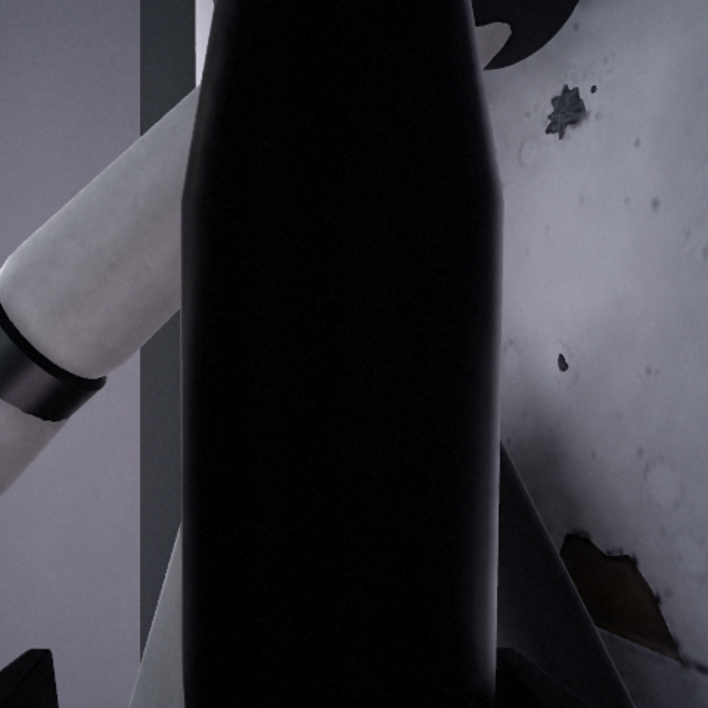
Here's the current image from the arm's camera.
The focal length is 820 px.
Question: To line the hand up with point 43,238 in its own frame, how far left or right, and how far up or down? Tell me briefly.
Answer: Move 8.5cm left and 1.5cm up.

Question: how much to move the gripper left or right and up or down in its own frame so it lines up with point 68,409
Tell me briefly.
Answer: Go 8.2cm left and 5.4cm down.

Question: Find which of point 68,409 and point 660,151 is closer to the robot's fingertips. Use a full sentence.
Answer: From the fingertips, the nearer of point 68,409 and point 660,151 is point 68,409.

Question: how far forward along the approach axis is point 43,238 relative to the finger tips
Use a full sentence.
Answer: Moving straight along its axis, the tool tip reaches the level of point 43,238 after 21.1cm.

